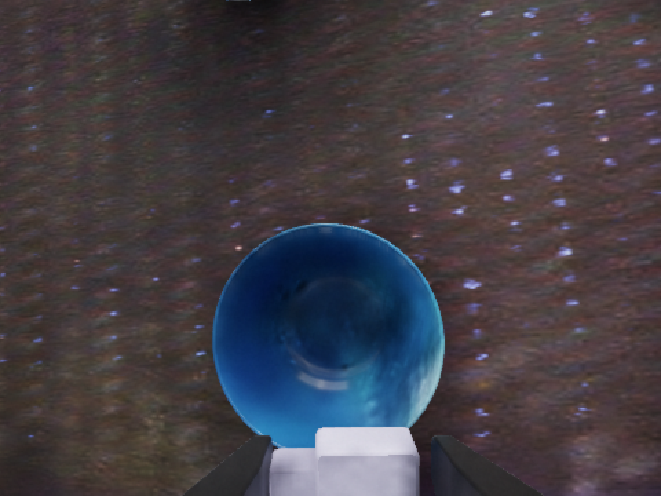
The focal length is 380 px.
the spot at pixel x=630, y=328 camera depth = 7.2 inches.
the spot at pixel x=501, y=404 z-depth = 7.4 inches.
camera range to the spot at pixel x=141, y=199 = 8.5 inches.
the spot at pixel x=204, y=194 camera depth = 8.4 inches.
